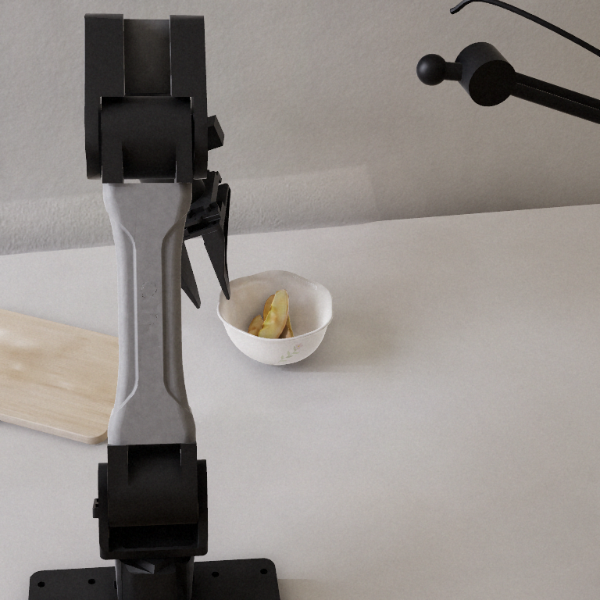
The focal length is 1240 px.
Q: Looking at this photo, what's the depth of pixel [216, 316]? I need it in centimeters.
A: 134.6 cm
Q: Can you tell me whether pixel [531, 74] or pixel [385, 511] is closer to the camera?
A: Pixel [385, 511]
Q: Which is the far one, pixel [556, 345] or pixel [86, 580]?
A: Pixel [556, 345]
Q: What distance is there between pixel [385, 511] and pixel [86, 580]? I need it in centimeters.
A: 27.7 cm
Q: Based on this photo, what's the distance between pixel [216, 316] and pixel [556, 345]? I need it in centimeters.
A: 36.9 cm
